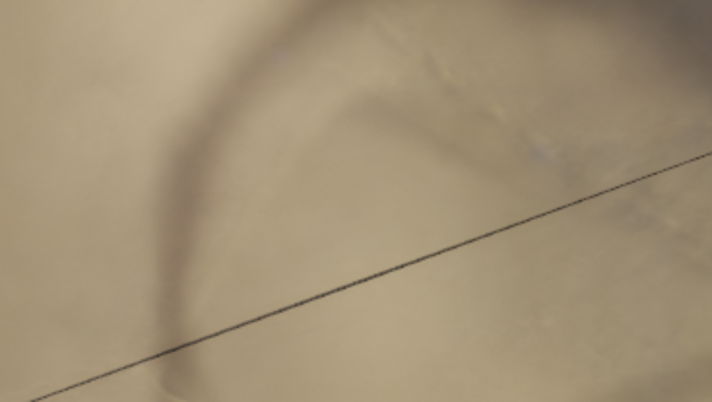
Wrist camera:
true distance the point at (x=268, y=189) to the point at (x=243, y=286) (centimetres): 2.8
true distance the point at (x=699, y=265) to the point at (x=485, y=222) (centimetres): 4.6
true distance the point at (x=229, y=158) to the point at (x=608, y=43) (centimetres): 7.2
the point at (x=699, y=265) camera depth (centimetres): 18.9
range to the point at (x=608, y=43) (centimetres): 15.6
